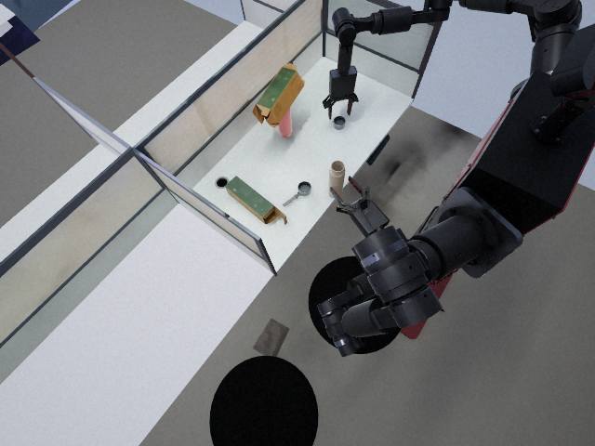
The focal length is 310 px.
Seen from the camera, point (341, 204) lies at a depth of 1103 millimeters.
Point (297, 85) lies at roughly 1209 millimeters from the camera.
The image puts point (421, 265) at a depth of 552 millimeters.
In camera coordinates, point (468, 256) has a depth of 594 millimeters.
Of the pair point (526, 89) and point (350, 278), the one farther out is point (350, 278).
